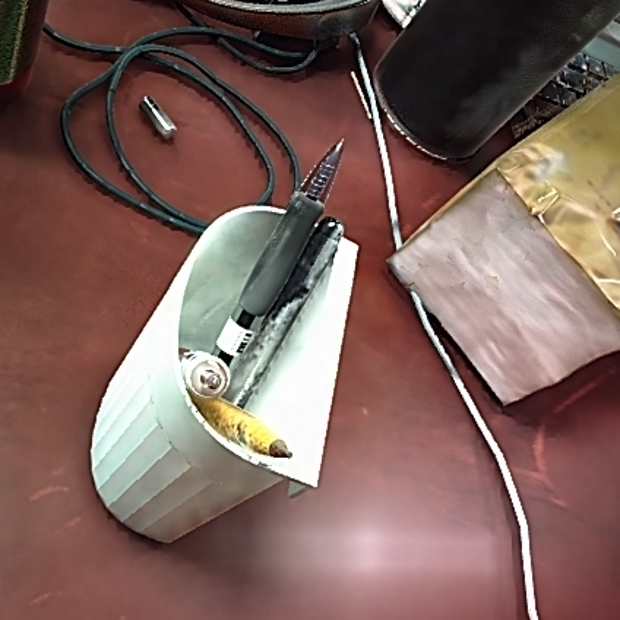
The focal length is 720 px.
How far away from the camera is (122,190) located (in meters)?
0.322

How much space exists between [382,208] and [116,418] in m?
0.228

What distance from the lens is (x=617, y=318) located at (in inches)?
12.80

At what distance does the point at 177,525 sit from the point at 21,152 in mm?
179

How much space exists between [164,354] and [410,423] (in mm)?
184

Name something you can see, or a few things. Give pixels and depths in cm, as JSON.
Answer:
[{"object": "black thermos", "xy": [505, 0], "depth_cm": 38.2}, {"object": "gold tissue pack", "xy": [553, 202], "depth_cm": 32.8}]

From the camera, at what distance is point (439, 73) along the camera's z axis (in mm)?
416

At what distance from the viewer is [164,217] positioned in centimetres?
32.7

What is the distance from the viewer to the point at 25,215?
0.295 metres

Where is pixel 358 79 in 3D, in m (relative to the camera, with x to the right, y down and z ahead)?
(0.027, -0.136, 0.456)

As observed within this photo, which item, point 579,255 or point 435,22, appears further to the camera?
point 435,22

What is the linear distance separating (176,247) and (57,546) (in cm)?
14.5

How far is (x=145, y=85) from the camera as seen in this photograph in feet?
1.197

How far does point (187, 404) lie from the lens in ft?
0.582

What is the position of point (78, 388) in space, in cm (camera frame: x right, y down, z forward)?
(-9.0, 3.0, 26.9)

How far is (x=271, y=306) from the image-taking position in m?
0.229
